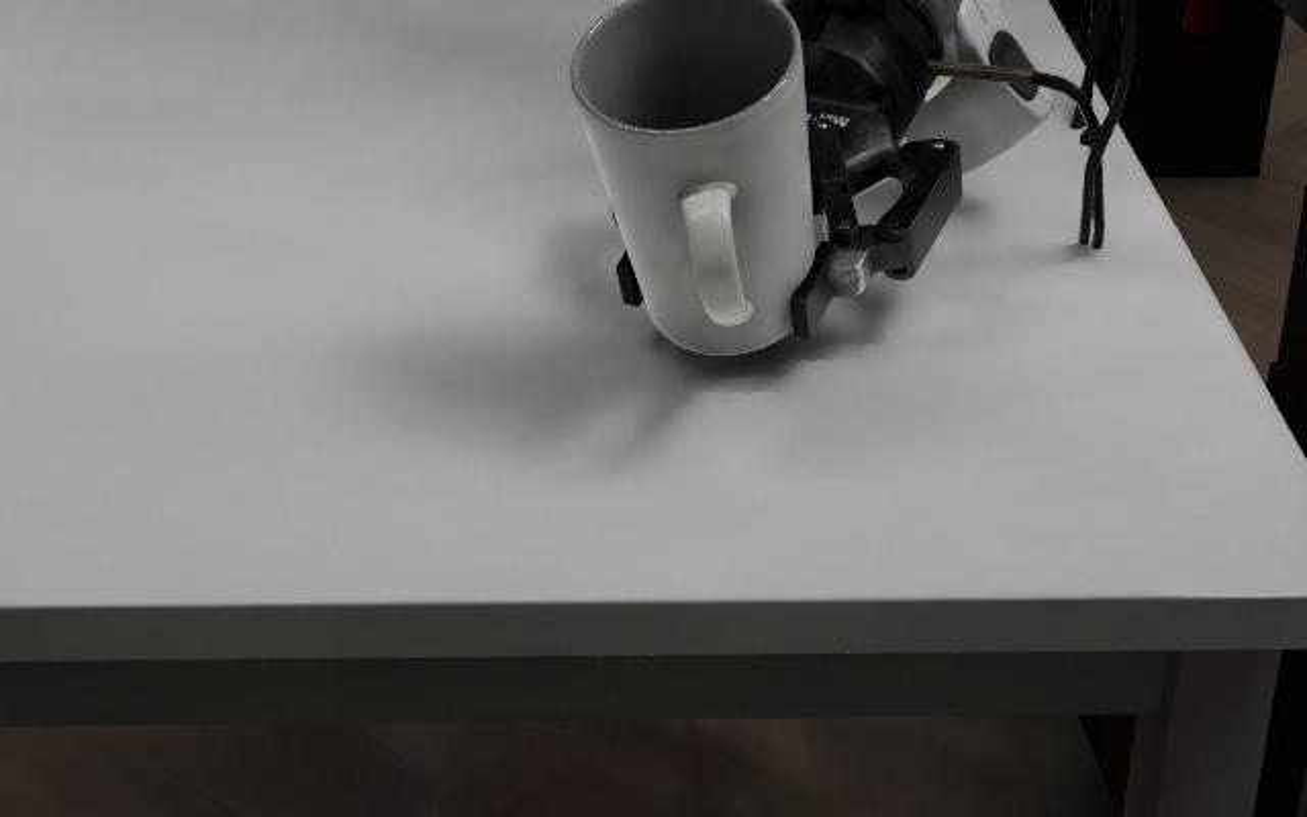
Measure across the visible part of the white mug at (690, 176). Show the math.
Real size: about 7.7 cm
Edge pixels: (604, 182), (810, 169)
Apparent size = sqrt((810 - 604)^2 + (182 - 169)^2) = 206 px
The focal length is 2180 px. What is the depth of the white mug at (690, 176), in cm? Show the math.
Distance = focal length * real size / apparent size = 2180 * 7.7 / 206 = 81.5 cm
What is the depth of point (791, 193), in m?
0.806
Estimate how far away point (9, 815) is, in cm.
173.9
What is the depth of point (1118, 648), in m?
0.742
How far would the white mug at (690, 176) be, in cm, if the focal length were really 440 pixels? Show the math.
Distance = focal length * real size / apparent size = 440 * 7.7 / 206 = 16.4 cm
